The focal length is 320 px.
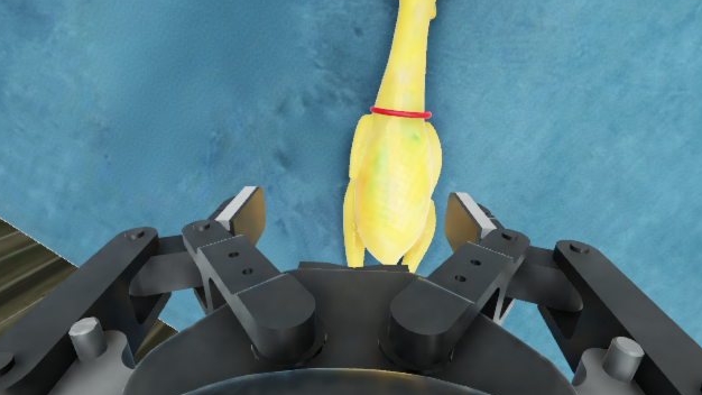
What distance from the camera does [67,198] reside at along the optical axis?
0.320 meters

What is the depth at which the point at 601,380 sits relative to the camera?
0.066 meters

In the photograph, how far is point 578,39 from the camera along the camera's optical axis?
251 mm

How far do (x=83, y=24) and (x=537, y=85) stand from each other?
1.255 feet

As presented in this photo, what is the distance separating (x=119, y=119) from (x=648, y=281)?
51.6 cm

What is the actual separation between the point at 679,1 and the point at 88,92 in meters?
0.484

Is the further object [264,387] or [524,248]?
[524,248]

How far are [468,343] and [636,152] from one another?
308mm

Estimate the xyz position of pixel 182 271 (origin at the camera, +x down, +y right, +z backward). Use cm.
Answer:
(2.4, -5.4, -10.3)

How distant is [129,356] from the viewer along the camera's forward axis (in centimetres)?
7.2

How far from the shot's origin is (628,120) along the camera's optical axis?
0.266m

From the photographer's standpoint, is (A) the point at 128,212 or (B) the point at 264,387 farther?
(A) the point at 128,212

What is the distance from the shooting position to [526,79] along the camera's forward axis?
0.858ft

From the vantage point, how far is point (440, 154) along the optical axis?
251 mm

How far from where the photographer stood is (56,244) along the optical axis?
1.106 feet

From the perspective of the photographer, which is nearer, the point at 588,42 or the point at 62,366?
the point at 62,366

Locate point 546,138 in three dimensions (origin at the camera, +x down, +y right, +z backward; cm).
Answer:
(-5.0, 16.6, -27.4)

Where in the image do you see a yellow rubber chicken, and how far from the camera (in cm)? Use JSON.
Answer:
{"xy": [403, 222], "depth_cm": 24.0}
